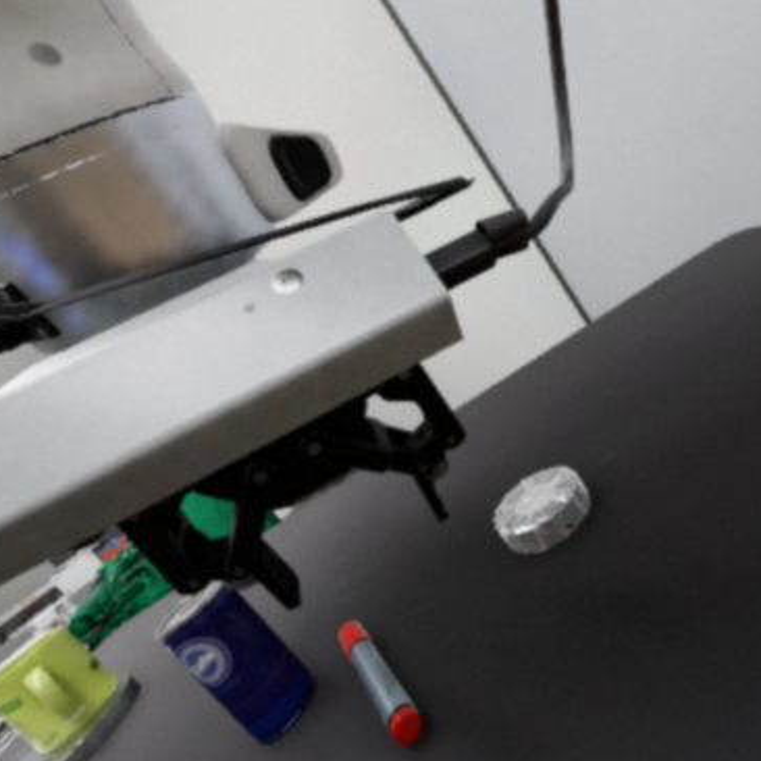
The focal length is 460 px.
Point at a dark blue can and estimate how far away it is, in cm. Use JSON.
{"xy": [231, 641], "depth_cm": 30.6}
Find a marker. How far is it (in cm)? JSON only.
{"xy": [383, 699], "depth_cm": 25.6}
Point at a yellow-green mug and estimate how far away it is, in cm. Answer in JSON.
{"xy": [53, 685], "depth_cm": 47.5}
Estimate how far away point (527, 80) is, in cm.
96.8
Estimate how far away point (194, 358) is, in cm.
10.0
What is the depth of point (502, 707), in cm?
22.7
